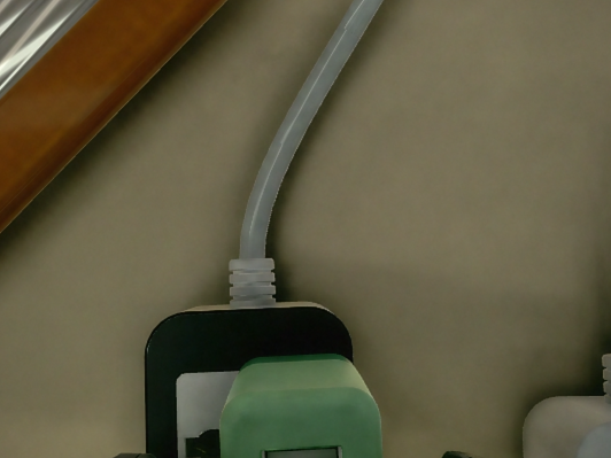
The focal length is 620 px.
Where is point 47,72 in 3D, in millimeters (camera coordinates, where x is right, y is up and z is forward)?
(-65, 39, 154)

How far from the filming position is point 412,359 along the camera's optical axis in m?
0.175

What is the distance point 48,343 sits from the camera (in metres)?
0.172

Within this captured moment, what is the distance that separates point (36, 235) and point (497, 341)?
0.442 feet

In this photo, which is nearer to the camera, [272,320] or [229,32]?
[272,320]

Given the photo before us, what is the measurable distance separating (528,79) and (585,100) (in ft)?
0.058

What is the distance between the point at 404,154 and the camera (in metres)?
0.181

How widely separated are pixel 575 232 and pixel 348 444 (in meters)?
0.115

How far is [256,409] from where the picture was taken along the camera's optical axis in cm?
9.7

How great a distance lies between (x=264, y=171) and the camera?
0.166 m

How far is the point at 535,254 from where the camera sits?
0.589 feet

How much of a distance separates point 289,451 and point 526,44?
0.143 m

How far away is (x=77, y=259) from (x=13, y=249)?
0.019 metres

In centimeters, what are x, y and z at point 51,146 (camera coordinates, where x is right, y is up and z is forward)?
(-6.3, 2.1, 15.2)

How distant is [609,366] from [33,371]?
15.6 cm

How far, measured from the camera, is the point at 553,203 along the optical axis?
0.594 ft

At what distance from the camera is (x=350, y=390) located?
9.9cm

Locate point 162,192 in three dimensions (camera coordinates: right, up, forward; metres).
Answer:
(-0.041, 0.011, 0.177)

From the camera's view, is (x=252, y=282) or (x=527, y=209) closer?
(x=252, y=282)

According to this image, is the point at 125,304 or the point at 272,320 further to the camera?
the point at 125,304

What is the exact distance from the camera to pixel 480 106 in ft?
0.601
